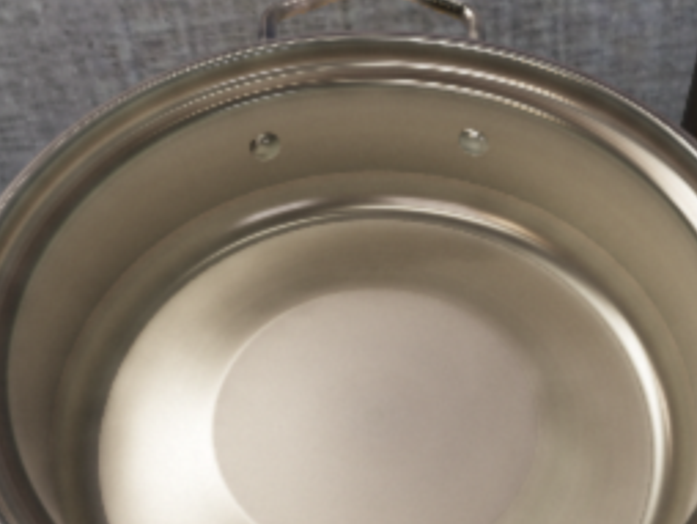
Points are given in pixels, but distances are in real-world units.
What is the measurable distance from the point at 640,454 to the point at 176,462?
0.210 ft

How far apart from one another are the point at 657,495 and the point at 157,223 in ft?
0.270

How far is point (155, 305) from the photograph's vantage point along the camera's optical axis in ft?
0.473

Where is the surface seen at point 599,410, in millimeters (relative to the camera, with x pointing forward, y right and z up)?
(129, 36, -21)

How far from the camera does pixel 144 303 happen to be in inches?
5.66

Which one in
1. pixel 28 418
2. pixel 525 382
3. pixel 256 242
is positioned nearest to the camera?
pixel 28 418

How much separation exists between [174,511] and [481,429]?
44mm

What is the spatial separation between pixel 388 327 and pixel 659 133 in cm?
4.8

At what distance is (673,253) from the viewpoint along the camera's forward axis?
0.124m

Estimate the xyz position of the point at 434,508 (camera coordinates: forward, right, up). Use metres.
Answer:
(0.119, 0.011, -0.033)

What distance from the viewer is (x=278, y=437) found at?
0.128 m

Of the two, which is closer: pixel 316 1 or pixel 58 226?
pixel 58 226

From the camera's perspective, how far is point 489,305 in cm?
14.2

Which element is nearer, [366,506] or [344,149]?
[366,506]

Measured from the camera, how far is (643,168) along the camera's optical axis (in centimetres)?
12.5

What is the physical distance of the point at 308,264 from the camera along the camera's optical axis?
0.150 metres

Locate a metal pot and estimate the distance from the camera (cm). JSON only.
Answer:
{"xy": [432, 467], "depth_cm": 12.4}

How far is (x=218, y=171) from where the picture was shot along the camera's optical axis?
14.4cm
